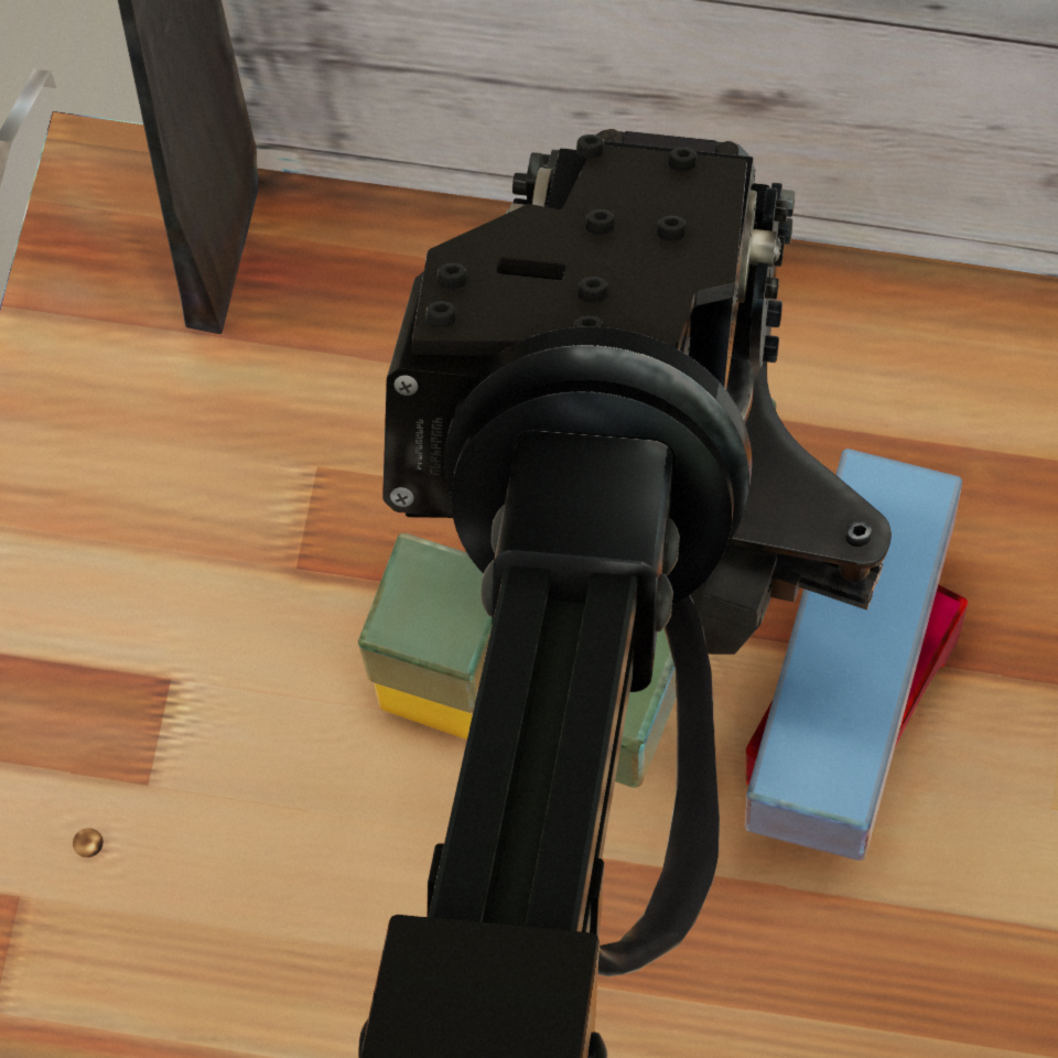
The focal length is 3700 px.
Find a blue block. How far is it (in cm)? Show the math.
Pixel: (838, 684)
Edge pixels: (790, 637), (915, 670)
Apparent size = √((915 - 790)² + (670 - 637)²) = 129 px
True size ≈ 3.0 cm
Depth = focal length × true size / apparent size = 3700 × 3.0 / 129 = 86.0 cm
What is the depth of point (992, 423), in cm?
93.3
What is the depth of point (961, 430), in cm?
93.3
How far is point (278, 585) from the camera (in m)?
0.924
